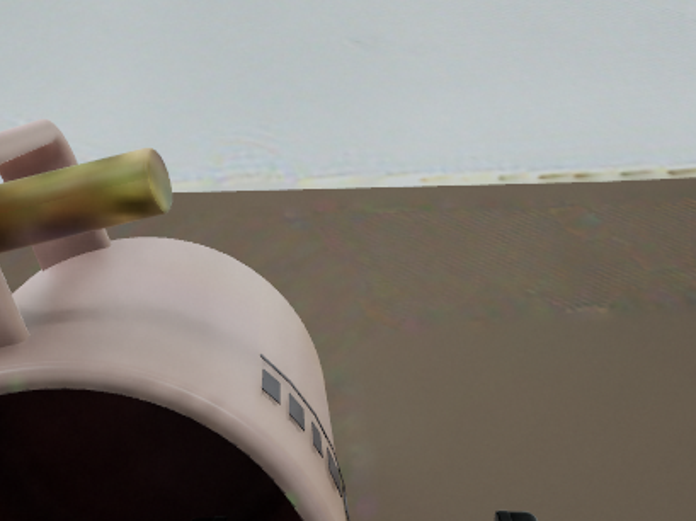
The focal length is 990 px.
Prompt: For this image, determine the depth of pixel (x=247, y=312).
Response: 18.4 centimeters

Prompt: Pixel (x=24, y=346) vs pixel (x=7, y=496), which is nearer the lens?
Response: pixel (x=24, y=346)

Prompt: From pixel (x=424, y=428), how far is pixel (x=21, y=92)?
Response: 31.2 centimeters

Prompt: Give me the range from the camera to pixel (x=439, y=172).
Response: 52.0 centimeters

